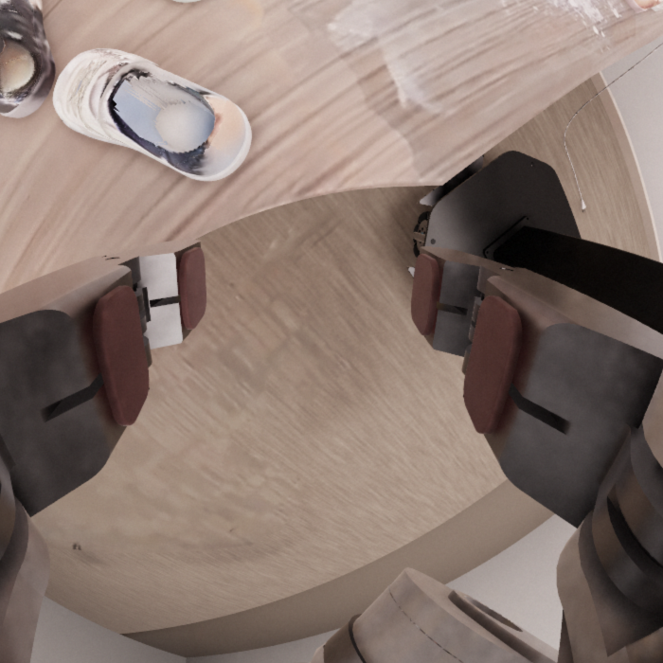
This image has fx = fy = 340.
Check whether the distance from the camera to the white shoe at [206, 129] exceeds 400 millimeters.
No
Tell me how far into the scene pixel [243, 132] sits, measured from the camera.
~191 millimeters
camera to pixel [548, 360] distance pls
~50 millimeters
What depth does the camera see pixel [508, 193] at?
~738 millimeters
